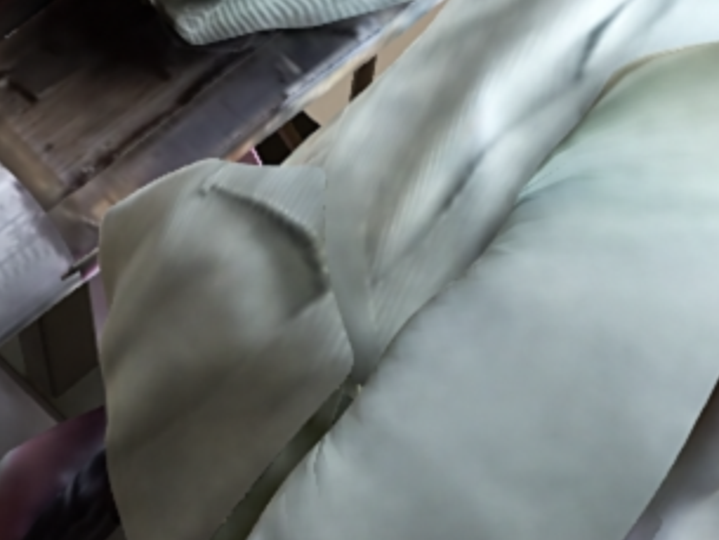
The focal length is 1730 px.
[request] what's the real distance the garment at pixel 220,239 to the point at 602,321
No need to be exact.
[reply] 12 cm.
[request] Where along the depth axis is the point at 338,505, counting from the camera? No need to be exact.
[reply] 42 cm.
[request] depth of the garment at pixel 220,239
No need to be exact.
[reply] 50 cm.
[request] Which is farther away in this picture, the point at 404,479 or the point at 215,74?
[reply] The point at 215,74.
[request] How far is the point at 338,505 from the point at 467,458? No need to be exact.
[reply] 4 cm.
